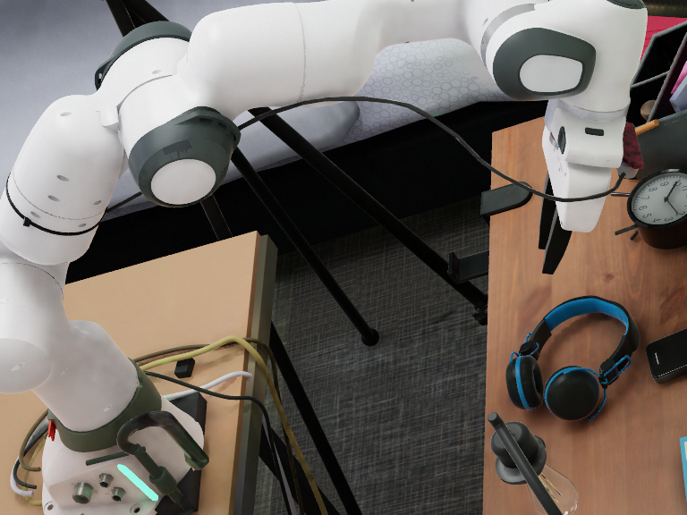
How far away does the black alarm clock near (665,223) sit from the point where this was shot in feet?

About 8.7 ft.

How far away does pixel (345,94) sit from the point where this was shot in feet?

About 7.8 ft.

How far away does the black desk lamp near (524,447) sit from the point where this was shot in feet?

About 6.9 ft.

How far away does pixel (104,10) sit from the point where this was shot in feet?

About 13.4 ft.

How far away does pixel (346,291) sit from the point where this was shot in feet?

About 13.4 ft.

